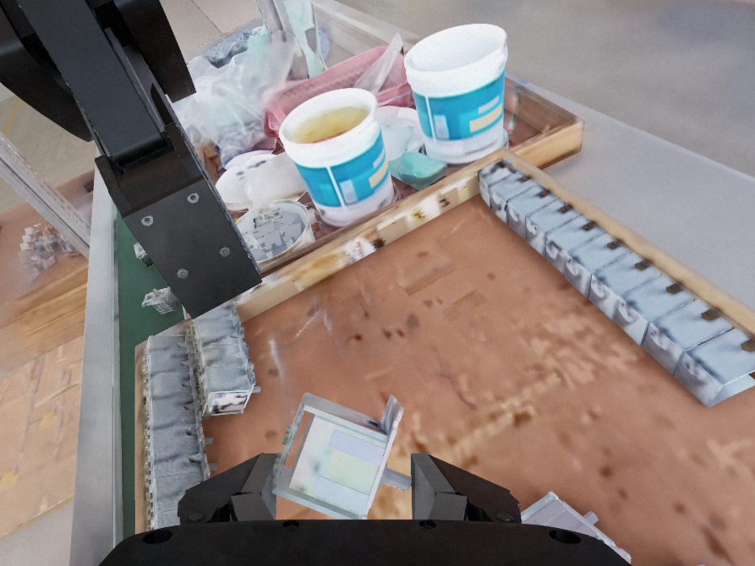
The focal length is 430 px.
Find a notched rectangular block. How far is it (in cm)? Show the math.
Position in the image: (652, 294)
Edge pixels: (622, 328), (674, 282)
Size in the image = sqrt((674 - 622)^2 + (328 - 282)^2) = 69 px
Real size: about 4.2 cm
Distance = focal length * real size / size in the image = 430 * 4.2 / 69 = 26.2 cm
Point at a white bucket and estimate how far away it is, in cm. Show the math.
Position in the image: (338, 184)
Edge pixels: (300, 175), (382, 138)
Size in the image = sqrt((382 - 300)^2 + (175 - 138)^2) = 90 px
Real size: about 11.0 cm
Distance = focal length * real size / size in the image = 430 * 11.0 / 90 = 52.6 cm
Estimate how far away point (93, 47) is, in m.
0.120
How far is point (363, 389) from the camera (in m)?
0.329
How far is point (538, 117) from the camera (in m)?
0.595
